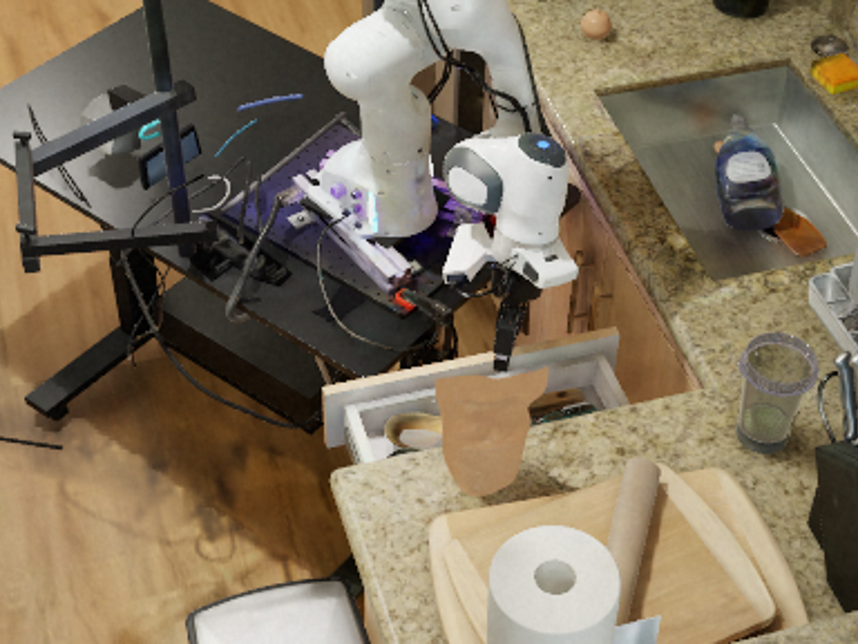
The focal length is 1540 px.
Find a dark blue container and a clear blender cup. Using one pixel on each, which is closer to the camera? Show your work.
Dark blue container: at (749, 155), depth ≈ 277.1 cm
Clear blender cup: at (785, 379), depth ≈ 213.6 cm
Depths: 213.6 < 277.1
Answer: clear blender cup
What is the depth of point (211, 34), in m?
3.003
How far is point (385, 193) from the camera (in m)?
2.472
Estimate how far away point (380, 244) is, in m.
2.508
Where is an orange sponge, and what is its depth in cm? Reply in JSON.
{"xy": [852, 74], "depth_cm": 276.0}
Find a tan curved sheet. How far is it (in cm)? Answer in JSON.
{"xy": [481, 463], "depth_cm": 203.6}
